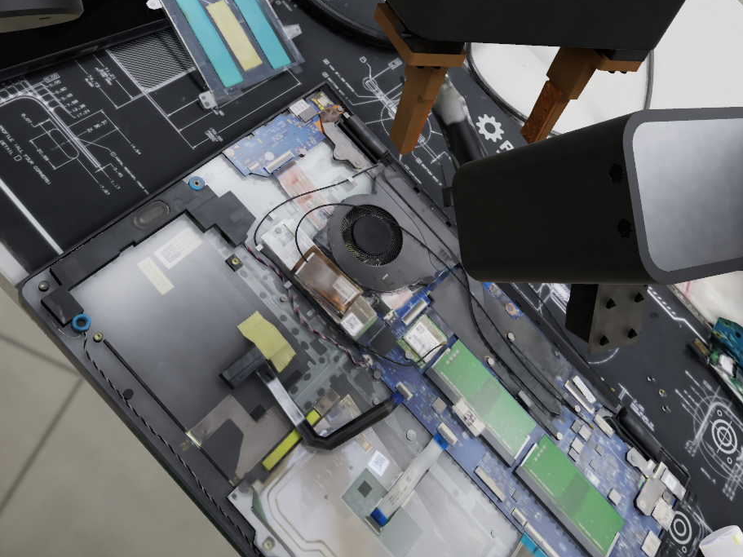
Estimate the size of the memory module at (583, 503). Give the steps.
Real size ~ 7.0 cm
Opposite edges: (533, 450), (614, 537)
Size in pixels = sqrt((614 - 533)**2 + (537 - 450)**2) = 119 px
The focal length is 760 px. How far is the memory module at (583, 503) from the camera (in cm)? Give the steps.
Distance from the camera = focal length * real size / size in pixels = 760 * 7.0 / 119 = 44.7 cm
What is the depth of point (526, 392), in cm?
47.7
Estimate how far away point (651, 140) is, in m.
0.21
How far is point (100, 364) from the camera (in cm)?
38.2
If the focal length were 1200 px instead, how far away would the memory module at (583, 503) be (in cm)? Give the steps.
Distance from the camera = focal length * real size / size in pixels = 1200 * 7.0 / 119 = 70.6 cm
